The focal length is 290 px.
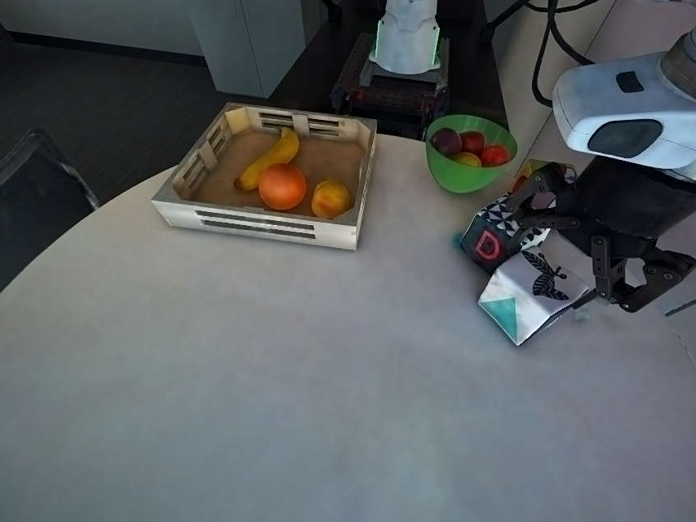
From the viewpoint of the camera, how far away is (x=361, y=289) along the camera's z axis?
414 mm

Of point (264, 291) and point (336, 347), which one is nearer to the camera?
point (336, 347)

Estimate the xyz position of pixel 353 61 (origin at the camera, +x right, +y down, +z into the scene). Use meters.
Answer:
(0.021, -0.582, 0.847)

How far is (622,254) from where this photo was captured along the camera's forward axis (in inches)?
8.97

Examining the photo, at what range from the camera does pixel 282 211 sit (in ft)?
1.62

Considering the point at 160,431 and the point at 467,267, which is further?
the point at 467,267

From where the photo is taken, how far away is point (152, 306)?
0.40 meters

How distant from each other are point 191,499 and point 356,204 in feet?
1.25

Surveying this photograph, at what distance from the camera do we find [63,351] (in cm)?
37.2

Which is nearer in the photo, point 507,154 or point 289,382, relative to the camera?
point 289,382

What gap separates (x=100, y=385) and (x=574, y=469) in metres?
0.53

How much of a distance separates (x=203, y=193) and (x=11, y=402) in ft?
1.12

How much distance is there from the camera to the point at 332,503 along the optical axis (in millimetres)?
281

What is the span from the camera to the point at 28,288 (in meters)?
0.42

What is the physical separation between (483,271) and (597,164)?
0.24 m

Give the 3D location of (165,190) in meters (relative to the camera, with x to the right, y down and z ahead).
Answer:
(-0.268, -0.104, 0.450)

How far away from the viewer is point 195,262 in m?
0.44
